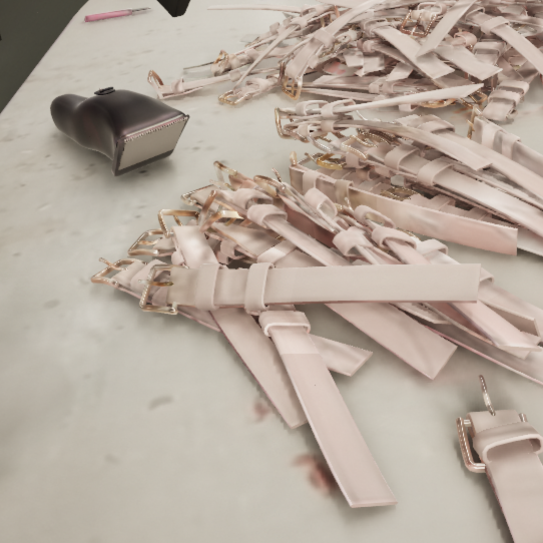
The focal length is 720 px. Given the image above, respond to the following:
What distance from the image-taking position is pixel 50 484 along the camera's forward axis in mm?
283

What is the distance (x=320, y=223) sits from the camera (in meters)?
0.37

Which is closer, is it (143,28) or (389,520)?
(389,520)

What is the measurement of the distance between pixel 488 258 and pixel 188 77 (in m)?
0.46

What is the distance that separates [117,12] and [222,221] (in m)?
0.74

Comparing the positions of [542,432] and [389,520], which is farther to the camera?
[542,432]

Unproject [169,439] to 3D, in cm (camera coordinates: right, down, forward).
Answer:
(-4.2, 6.9, 29.8)

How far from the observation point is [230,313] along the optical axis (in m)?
0.36

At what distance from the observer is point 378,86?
0.61m

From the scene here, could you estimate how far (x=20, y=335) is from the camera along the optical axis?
14.71 inches

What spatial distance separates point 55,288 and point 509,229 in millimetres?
251

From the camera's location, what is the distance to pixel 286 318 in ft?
1.10

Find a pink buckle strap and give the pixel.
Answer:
[499, 445]

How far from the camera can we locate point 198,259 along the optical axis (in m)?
0.39

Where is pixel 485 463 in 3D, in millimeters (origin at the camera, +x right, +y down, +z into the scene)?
(76, 68, 259)

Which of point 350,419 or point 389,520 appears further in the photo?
point 350,419

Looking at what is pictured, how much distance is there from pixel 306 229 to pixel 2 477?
202 mm

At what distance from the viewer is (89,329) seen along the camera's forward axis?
1.221 feet
